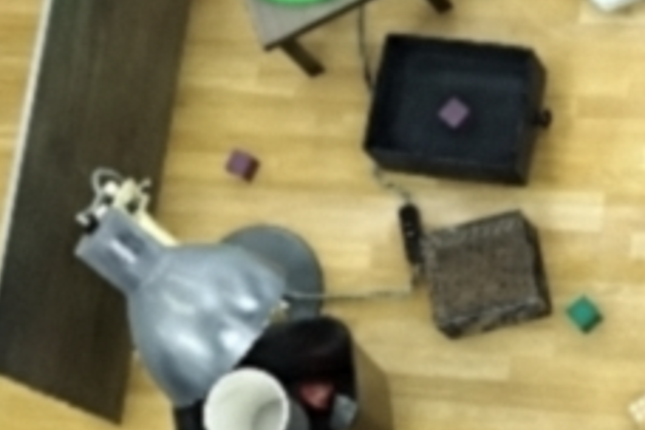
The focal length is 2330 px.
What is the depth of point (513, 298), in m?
2.33
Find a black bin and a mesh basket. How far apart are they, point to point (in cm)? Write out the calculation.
Black bin: pixel (487, 154), depth ≈ 245.3 cm
Mesh basket: pixel (468, 289), depth ≈ 235.4 cm
Offset across the image ≈ 13.5 cm
Depth offset = 245.3 - 235.4 = 9.9 cm
Straight-line distance = √(offset across the image² + depth offset²) = √(13.5² + 9.9²) = 16.7 cm
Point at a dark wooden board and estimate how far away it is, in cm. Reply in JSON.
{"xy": [125, 18], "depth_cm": 250.4}
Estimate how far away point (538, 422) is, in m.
2.35
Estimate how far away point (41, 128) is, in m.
2.34
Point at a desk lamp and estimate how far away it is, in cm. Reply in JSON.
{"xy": [176, 287], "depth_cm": 200.4}
